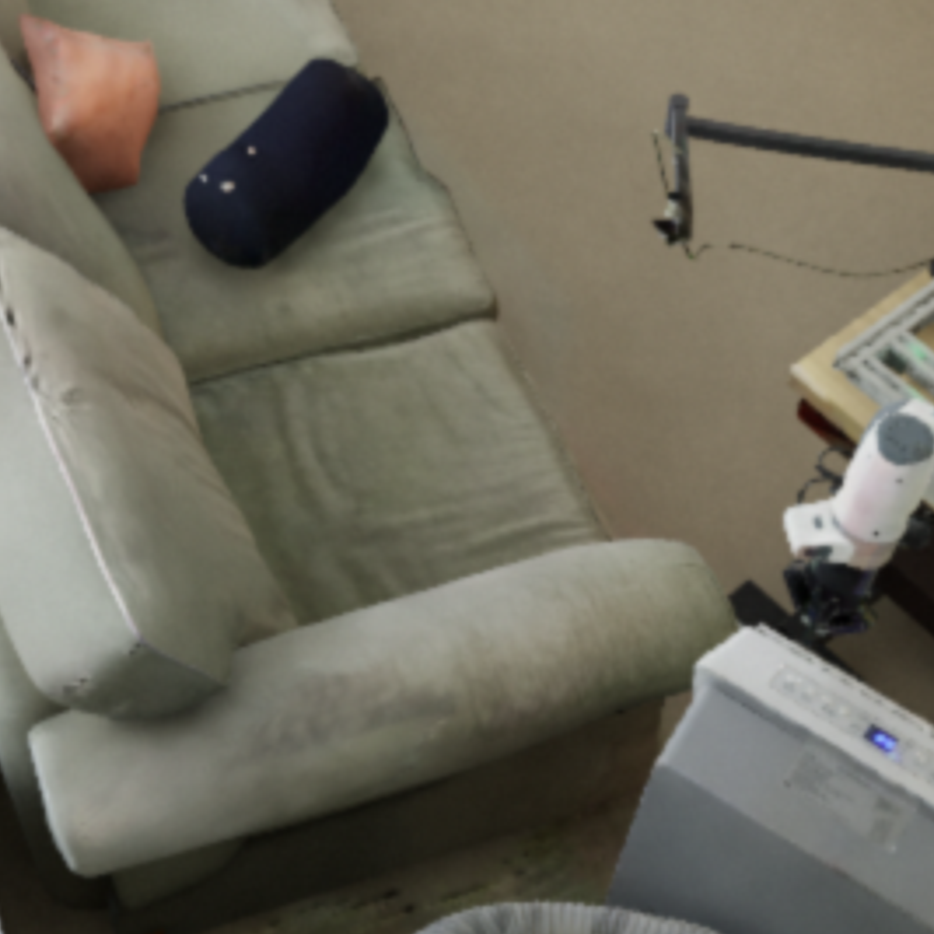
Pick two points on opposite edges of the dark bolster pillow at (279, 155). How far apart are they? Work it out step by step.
Physical span ~ 18.6 cm
Edge pixels: (250, 126), (332, 208)
Span in the image = sqrt((332 - 250)**2 + (208 - 126)**2) = 116 px
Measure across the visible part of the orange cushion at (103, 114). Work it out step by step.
Physical span ~ 26.2 cm
Edge pixels: (85, 31), (119, 188)
Span in the image = sqrt((119 - 85)**2 + (188 - 31)**2) = 161 px
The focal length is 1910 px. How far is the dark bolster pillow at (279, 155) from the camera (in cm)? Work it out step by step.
Depth = focal length * physical span / span in the image = 1910 * 18.6 / 116 = 306.3 cm
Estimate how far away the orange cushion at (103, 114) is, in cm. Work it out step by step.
Depth = focal length * physical span / span in the image = 1910 * 26.2 / 161 = 310.8 cm
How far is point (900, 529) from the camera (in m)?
2.17
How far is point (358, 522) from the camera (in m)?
2.93
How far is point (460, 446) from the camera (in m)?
3.04
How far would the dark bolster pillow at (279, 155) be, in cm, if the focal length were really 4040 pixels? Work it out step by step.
Depth = focal length * physical span / span in the image = 4040 * 18.6 / 116 = 647.8 cm
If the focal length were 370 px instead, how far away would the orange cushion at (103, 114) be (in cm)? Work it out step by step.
Depth = focal length * physical span / span in the image = 370 * 26.2 / 161 = 60.2 cm
